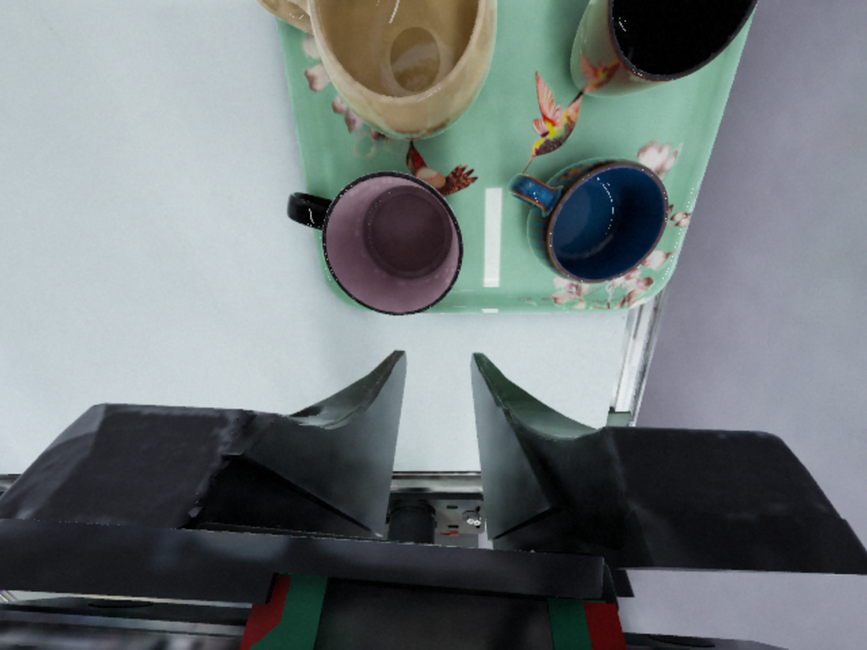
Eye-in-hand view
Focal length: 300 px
Input: Of the surface at (683, 114) and the pink mug located at (379, 267), which do my fingertips lie closer to?
Output: That would be the pink mug located at (379, 267).
Input: Of the surface at (370, 160) and the surface at (710, 85), which do my fingertips lie closer to?
Output: That would be the surface at (370, 160).
Input: If you want to line up with the dark blue mug located at (626, 202), is it a left or a right move?
Output: I'd say right.
